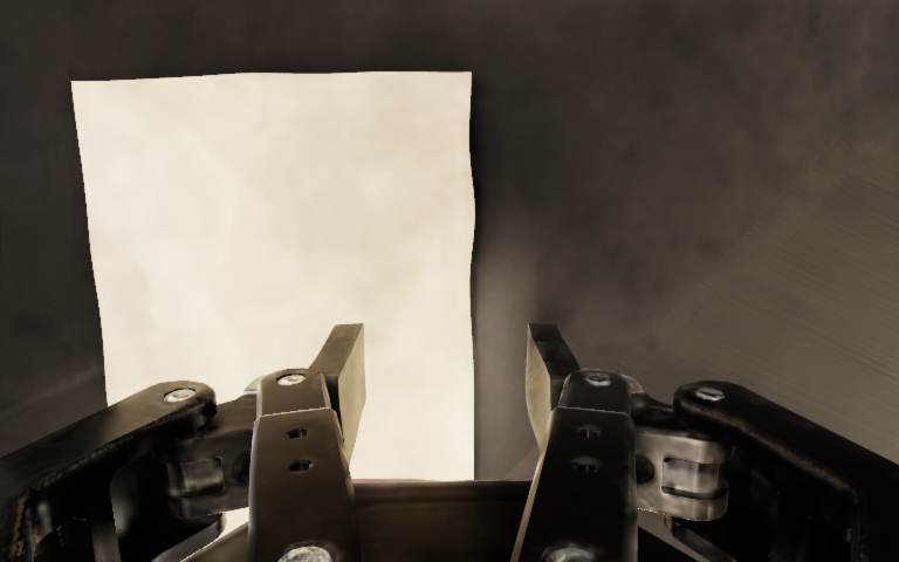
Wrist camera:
What left/right and up/down correction puts the point at (452,36) dead ahead of the jaws? right: 0.1 in; up: 3.2 in
Does the end effector need a leftward or rightward shift to align with the point at (638,95)? right
alignment move for the point at (16,105)? left: 4.5 in; up: 2.5 in
